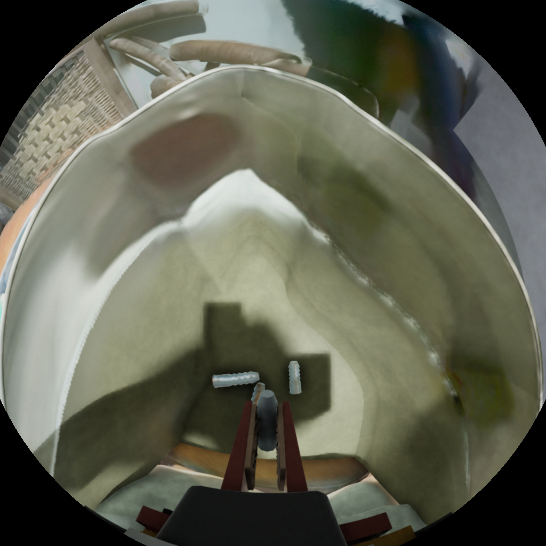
**Question:** Give me the difference in range between the wall plug at pixel (297, 386) and point (196, 105), the first being farther. Use centimeters. Just the number.
**Answer:** 6.9

**Question:** Give me the difference in range between point (180, 256) and point (407, 230), the first being farther. Use centimeters. Just the number.
**Answer:** 5.2

**Question:** Give me the difference in range between point (401, 339) and point (355, 123), the first being farther. Use centimeters. Just the number.
**Answer:** 5.2

**Question:** Give me the difference in range between point (318, 304) and point (445, 383), the first being farther. Use centimeters. Just the number.
**Answer:** 6.2

**Question:** For the log: distance between point (180, 256) and the wall plug at pixel (297, 386) in centimeters? Just the number.
**Answer:** 11.7

**Question:** Point (407, 230) to point (318, 304), how far in centimeters? Just the number.
**Answer:** 8.4

**Question:** Point (355, 123) to point (445, 383), how far in centimeters? Just the number.
**Answer:** 13.3

